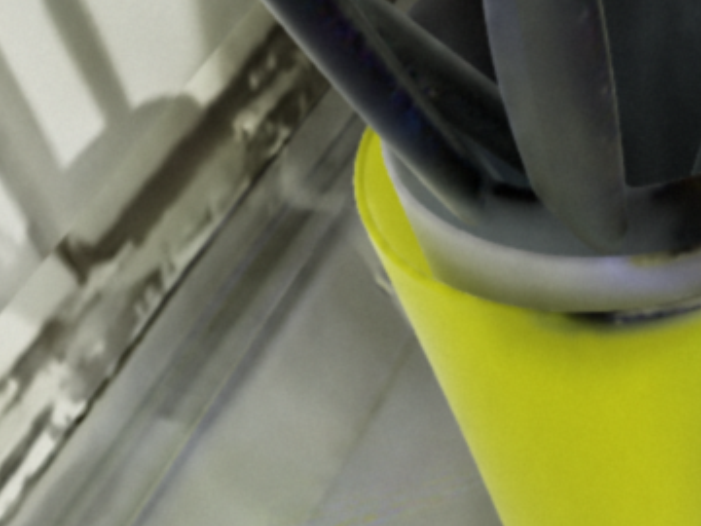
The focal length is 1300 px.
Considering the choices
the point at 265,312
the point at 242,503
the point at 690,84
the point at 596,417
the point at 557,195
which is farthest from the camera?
the point at 265,312

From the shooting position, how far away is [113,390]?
0.294 meters

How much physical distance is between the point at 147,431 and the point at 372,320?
6.7 cm

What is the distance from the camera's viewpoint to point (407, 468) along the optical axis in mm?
308

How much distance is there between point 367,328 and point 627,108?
0.382 ft

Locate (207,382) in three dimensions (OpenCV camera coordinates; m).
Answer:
(-0.034, 0.028, 0.307)

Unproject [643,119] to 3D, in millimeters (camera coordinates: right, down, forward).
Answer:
(53, -26, 236)

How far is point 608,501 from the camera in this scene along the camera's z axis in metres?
0.217

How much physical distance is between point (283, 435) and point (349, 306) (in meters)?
0.041

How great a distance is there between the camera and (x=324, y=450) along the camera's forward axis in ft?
1.028

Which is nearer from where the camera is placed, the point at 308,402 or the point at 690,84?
the point at 690,84

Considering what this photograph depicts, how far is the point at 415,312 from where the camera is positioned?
0.673 ft

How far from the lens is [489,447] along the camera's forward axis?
0.736ft

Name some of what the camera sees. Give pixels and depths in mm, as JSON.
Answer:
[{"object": "yellow cup", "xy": [553, 417], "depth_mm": 201}]

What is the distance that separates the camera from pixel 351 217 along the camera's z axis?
34.3 cm

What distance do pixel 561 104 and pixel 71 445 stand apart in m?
0.181

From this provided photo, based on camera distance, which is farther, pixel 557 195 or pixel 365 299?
pixel 365 299

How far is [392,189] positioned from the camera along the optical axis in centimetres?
22.7
